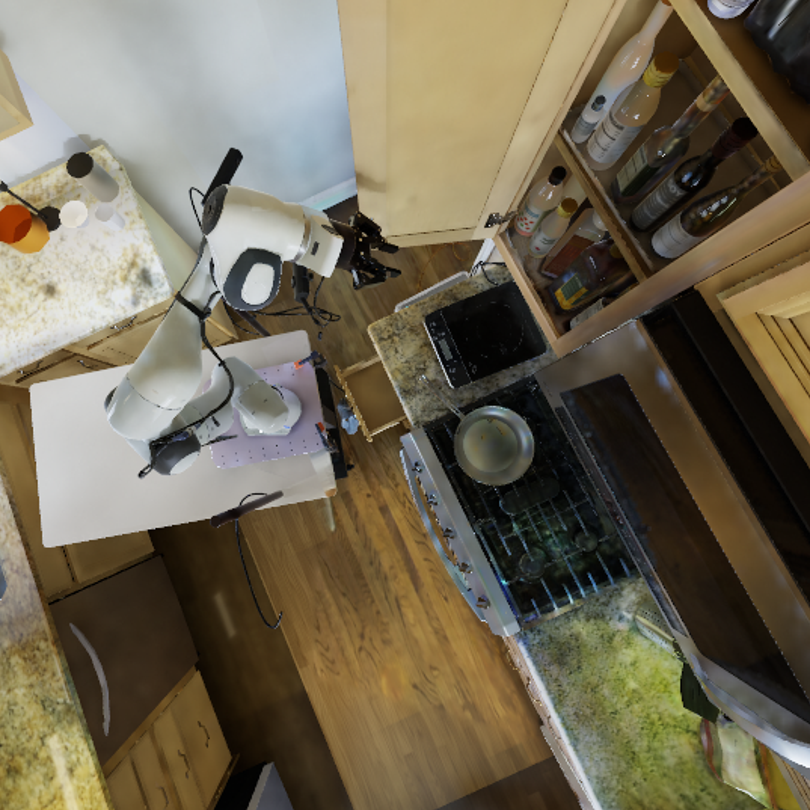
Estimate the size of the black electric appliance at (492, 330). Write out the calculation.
Real size ≈ 36.2 cm
Edge pixels: (435, 353), (532, 315)
Apparent size = sqrt((532 - 435)^2 + (353 - 315)^2) = 104 px
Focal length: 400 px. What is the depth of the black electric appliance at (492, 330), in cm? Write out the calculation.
Depth = focal length * real size / apparent size = 400 * 36.2 / 104 = 139.2 cm
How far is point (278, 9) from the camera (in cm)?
144.6
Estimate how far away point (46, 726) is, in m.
1.428
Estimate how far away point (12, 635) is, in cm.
147.5
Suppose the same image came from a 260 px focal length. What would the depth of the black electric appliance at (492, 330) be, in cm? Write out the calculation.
Depth = focal length * real size / apparent size = 260 * 36.2 / 104 = 90.5 cm
